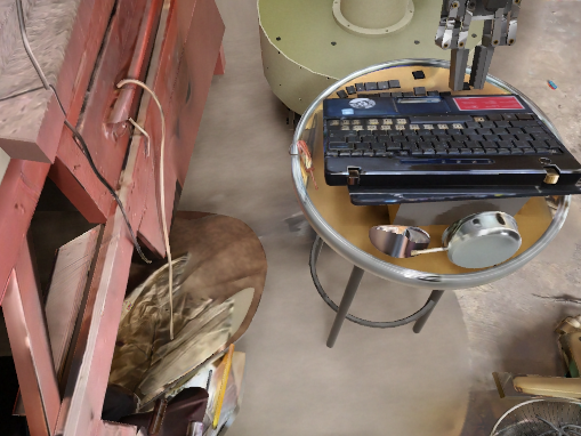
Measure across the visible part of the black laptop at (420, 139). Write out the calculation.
Physical size ≈ 27.7 cm
Opposite edges: (323, 139), (559, 139)
Size in the image = 559 - 323 = 236 px
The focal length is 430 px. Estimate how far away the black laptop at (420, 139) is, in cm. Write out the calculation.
Distance from the camera = focal length * physical size / size in the image = 430 * 27.7 / 236 = 50.5 cm
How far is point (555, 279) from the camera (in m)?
1.073
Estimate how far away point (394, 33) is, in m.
1.003
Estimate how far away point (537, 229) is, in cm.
55.6
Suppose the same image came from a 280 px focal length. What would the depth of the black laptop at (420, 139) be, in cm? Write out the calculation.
Distance from the camera = focal length * physical size / size in the image = 280 * 27.7 / 236 = 32.9 cm
